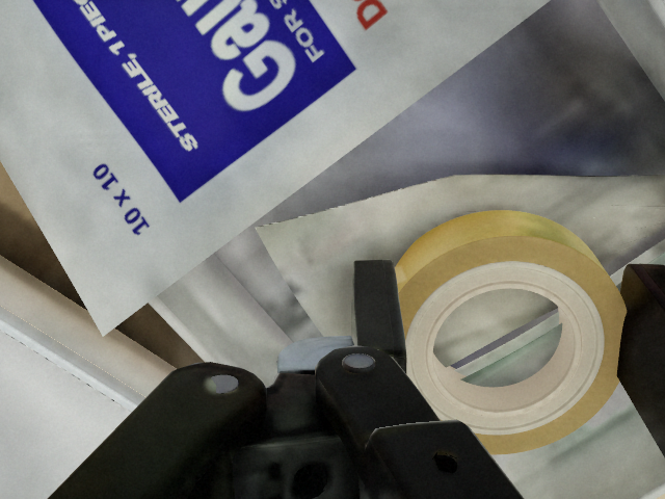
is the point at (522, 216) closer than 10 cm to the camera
No
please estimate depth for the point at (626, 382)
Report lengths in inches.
6.3
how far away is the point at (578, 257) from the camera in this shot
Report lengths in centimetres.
15.6
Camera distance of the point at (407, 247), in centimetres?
16.8
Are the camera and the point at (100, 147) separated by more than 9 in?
No
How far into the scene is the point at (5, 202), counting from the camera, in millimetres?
198
